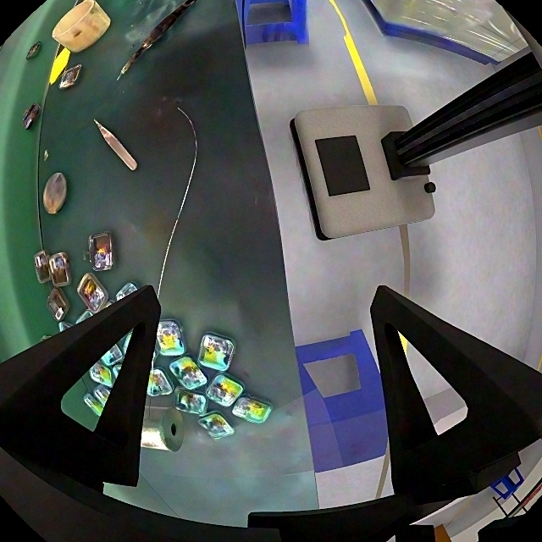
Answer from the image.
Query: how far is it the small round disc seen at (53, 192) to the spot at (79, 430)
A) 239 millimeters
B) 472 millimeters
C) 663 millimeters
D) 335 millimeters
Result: D
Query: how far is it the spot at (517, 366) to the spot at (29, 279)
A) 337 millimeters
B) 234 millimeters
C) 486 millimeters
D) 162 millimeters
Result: C
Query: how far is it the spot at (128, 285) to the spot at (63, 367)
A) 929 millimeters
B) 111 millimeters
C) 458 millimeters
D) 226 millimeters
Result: D
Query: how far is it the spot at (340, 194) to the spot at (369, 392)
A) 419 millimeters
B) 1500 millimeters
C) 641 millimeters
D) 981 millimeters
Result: C
